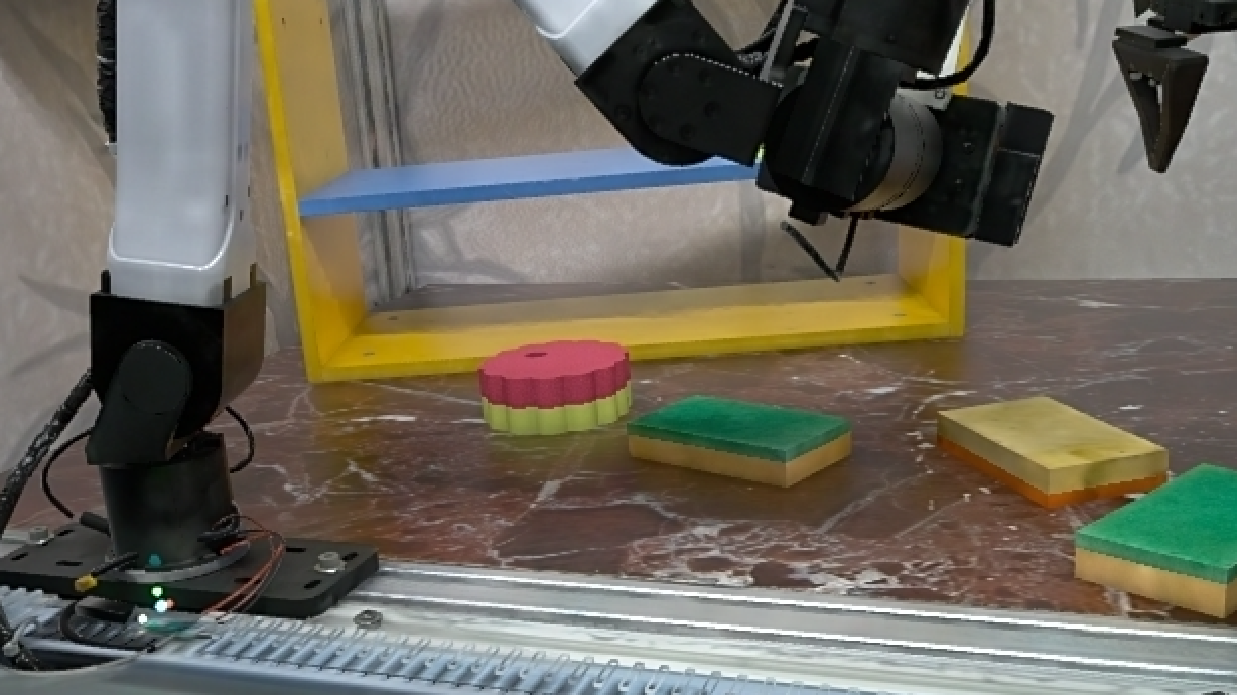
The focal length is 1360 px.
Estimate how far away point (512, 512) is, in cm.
75.4
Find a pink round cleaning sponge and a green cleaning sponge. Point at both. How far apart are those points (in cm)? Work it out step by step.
Pink round cleaning sponge: pixel (563, 375), depth ~ 87.9 cm
Green cleaning sponge: pixel (1175, 534), depth ~ 59.2 cm
Offset across the image ~ 28.1 cm
Depth offset = 87.9 - 59.2 = 28.7 cm
Straight-line distance = sqrt(offset across the image**2 + depth offset**2) = sqrt(28.1**2 + 28.7**2) = 40.2 cm
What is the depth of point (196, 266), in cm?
61.1
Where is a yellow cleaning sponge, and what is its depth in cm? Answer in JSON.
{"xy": [1076, 468], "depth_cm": 69.0}
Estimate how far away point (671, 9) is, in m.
0.555
